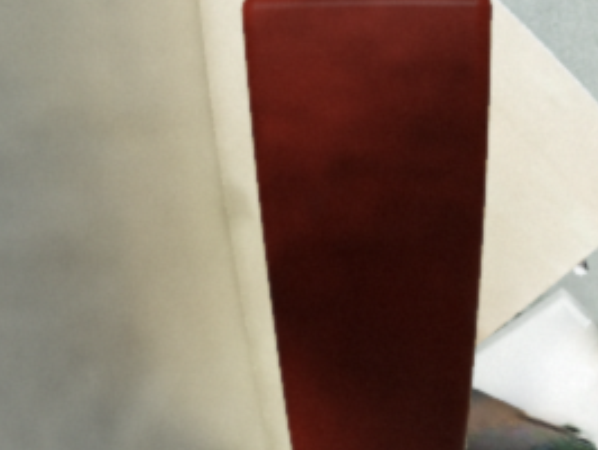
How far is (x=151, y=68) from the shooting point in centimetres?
28.9

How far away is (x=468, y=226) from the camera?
0.104 meters

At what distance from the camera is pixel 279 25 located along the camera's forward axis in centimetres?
9.6

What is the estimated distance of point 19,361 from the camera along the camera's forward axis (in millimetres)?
195

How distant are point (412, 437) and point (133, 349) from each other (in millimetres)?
177

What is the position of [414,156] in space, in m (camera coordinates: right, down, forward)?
(0.019, -0.011, 0.101)

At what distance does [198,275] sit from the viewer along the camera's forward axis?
1.153 feet

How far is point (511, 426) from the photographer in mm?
579

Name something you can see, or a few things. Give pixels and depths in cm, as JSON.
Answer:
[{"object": "red rectangular block", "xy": [394, 230], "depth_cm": 10.8}]

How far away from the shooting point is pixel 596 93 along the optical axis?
1132mm

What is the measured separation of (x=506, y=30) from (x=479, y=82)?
248mm

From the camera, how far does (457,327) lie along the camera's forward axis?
0.114 meters

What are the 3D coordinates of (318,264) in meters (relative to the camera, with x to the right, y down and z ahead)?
(0.003, 0.007, 0.114)

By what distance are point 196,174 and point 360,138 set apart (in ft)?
0.837
